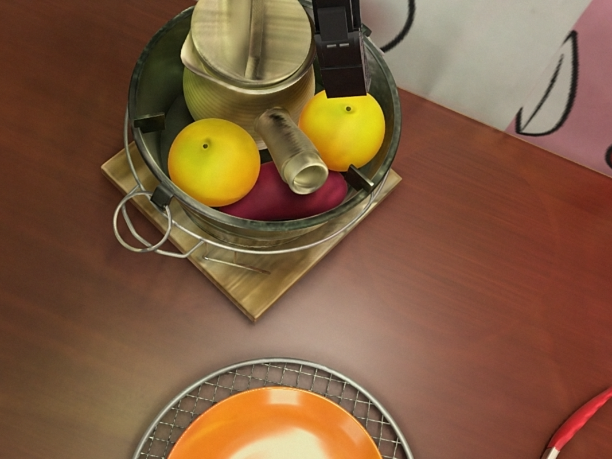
Prompt: Quick one: the spot at (x=474, y=135) nearer the lens than the orange seen at (x=195, y=167)? Return a boolean.
Response: False

Prompt: Report the point-to-point distance between the round metal container seen at (x=167, y=117) and the orange seen at (x=195, y=167).
Response: Best guess: 13.2 centimeters.

Prompt: Find the depth of the round wire grill seen at (x=172, y=404).
Response: Roughly 69.4 centimeters.

Prompt: Could you check if the round metal container seen at (x=167, y=117) is closer to the camera than 40 centimeters? Return a boolean.
Response: False

Prompt: Distance from the round wire grill seen at (x=172, y=404) to the spot at (x=521, y=304)?
Response: Close to 36.2 centimeters.

